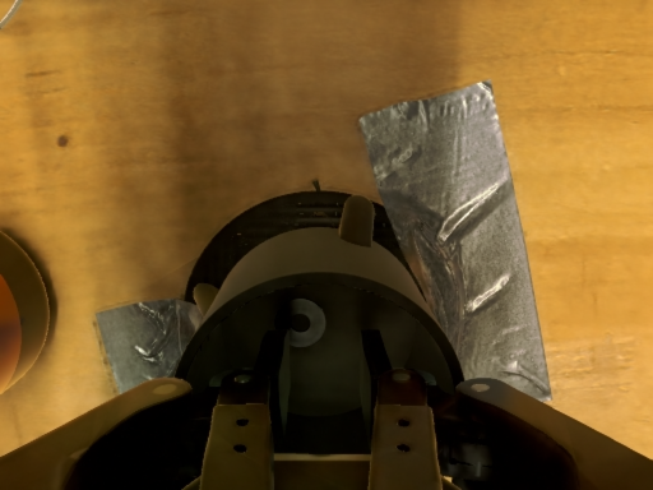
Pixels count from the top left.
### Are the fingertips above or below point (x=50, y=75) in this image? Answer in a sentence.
The fingertips appear below point (x=50, y=75) in the image.

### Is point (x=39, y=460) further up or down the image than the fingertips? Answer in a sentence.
In the image, point (x=39, y=460) appears further down.

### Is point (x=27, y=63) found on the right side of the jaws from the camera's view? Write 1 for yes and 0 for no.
0

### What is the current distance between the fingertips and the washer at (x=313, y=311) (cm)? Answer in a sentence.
The separation between the fingertips and the washer at (x=313, y=311) measures 2.5 cm.

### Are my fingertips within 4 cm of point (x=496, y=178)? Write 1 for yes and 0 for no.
0

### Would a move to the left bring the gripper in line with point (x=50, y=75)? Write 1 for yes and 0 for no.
1

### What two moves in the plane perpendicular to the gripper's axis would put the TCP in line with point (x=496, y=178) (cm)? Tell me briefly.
Go 6.3 cm right and 5.8 cm up.

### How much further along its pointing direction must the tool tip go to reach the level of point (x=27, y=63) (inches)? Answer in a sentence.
Point (x=27, y=63) lies ahead of the gripper tips, along the gripper axis, by 1.2 in.

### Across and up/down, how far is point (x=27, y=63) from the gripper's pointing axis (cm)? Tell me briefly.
Go 10.4 cm left and 9.8 cm up.

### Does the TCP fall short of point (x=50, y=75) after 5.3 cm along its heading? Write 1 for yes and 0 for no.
0

